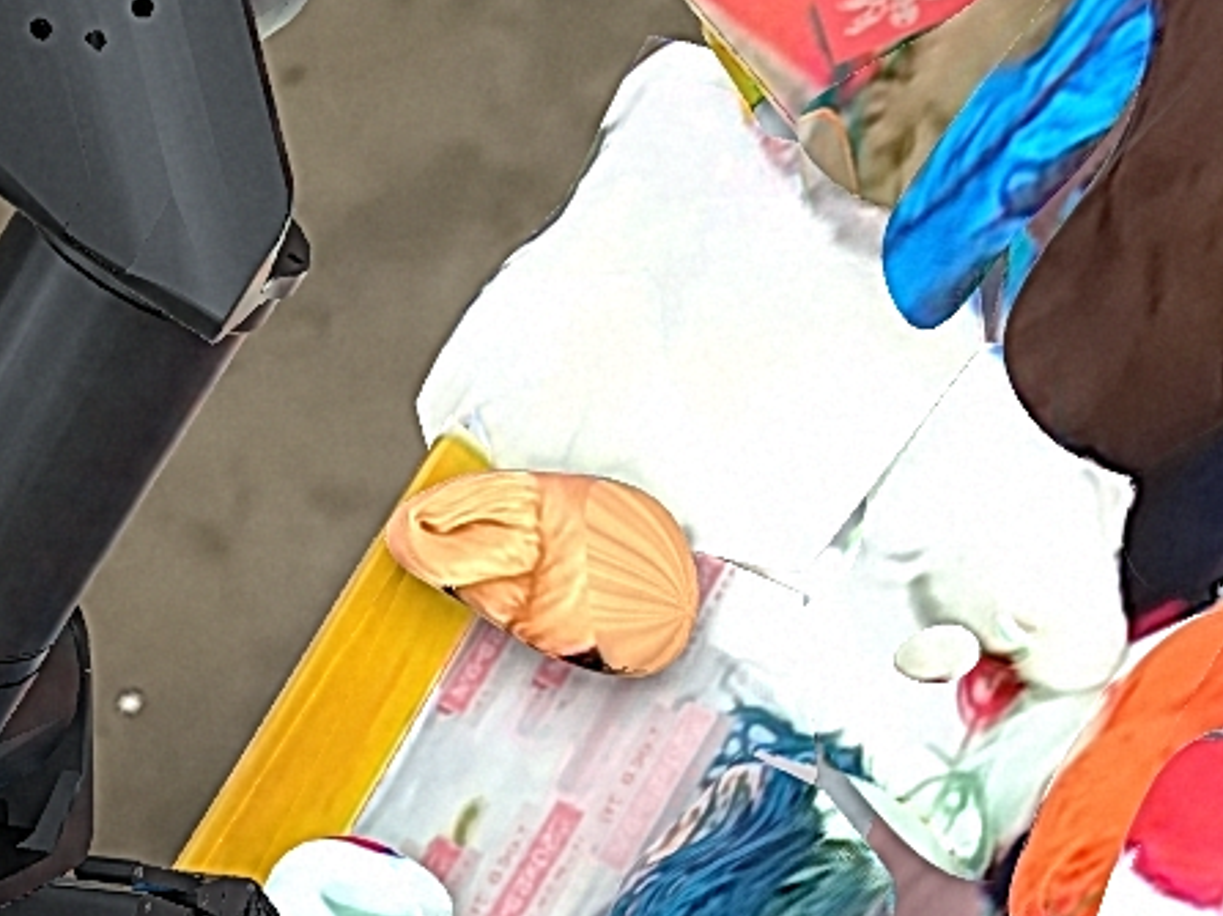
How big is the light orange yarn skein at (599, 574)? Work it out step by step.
True size ≈ 13.9 cm
Edge pixels: (428, 489), (695, 622)
Size in the image = √((695 − 428)² + (622 − 489)²) = 298 px
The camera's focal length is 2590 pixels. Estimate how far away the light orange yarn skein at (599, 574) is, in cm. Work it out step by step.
Depth = focal length × true size ÷ size in the image = 2590 × 13.9 ÷ 298 = 120.8 cm
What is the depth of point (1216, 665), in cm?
95.9
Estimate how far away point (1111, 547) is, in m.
1.095
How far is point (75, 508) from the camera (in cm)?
73.1
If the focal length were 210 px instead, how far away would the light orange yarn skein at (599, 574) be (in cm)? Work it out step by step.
Depth = focal length × true size ÷ size in the image = 210 × 13.9 ÷ 298 = 9.8 cm
